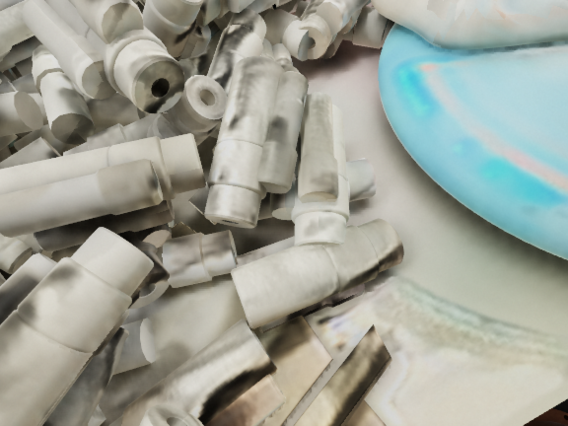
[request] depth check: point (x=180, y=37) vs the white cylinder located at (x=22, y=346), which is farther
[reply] I think point (x=180, y=37).
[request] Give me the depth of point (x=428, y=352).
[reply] That's 4.3 inches.
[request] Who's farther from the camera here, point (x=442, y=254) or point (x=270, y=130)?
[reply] Looks like point (x=442, y=254).
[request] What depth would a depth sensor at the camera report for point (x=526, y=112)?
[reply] Maybe 4.6 inches.
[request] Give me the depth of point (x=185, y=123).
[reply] 4.4 inches, roughly.
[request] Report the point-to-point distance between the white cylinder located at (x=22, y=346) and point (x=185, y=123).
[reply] I'd say 3.4 inches.
